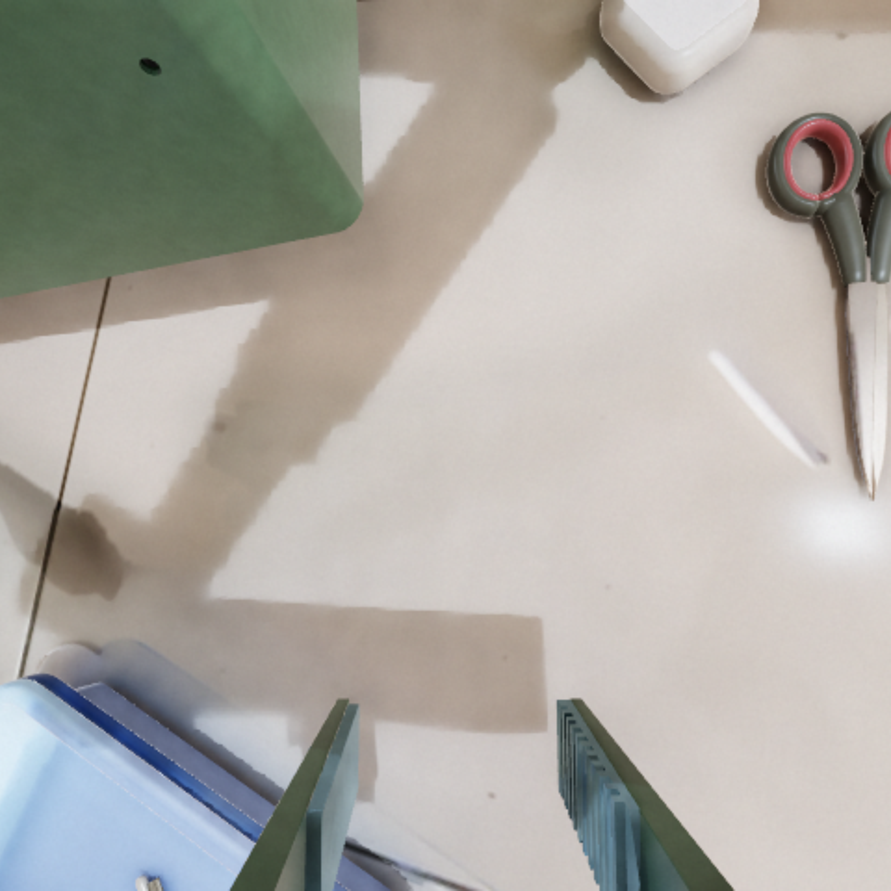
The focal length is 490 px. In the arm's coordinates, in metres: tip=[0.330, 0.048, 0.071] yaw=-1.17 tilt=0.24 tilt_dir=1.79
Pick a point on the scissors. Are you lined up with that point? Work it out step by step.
Scissors: pixel (871, 353)
Going straight down, the gripper lands at: (490, 665)
Error right in the picture ≈ 0.142 m
Error up in the picture ≈ 0.121 m
Picture right, in the arm's axes = (cos(yaw), sin(yaw)) = (cos(-1.17), sin(-1.17)) = (0.390, -0.921)
Picture up, in the arm's axes = (-sin(yaw), cos(yaw)) = (0.921, 0.390)
Move = error right × picture right + error up × picture up = 0.142 × (0.390, -0.921) + 0.121 × (0.921, 0.390) = (0.167, -0.084) m
New position = tip + move = (0.330, 0.048) + (0.167, -0.084) = (0.497, -0.036) m
Distance to move = √(0.167² + (-0.084)²) = 0.187 m
Lined up (within 0.02 m)? 0.187 ≥ 0.02, so no
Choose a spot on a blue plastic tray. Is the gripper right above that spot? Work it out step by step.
Blue plastic tray: pixel (95, 698)
Going straight down, the gripper lands at: (490, 665)
Error right in the picture ≈ -0.183 m
Error up in the picture ≈ -0.024 m
Picture right, in the arm's axes = (cos(yaw), sin(yaw)) = (cos(-1.17), sin(-1.17)) = (0.390, -0.921)
Picture up, in the arm's axes = (-sin(yaw), cos(yaw)) = (0.921, 0.390)
Move = error right × picture right + error up × picture up = -0.183 × (0.390, -0.921) + (-0.024) × (0.921, 0.390) = (-0.093, 0.159) m
New position = tip + move = (0.330, 0.048) + (-0.093, 0.159) = (0.237, 0.207) m
Distance to move = √((-0.093)² + 0.159²) = 0.184 m
Lined up (within 0.02 m)? 0.184 ≥ 0.02, so no
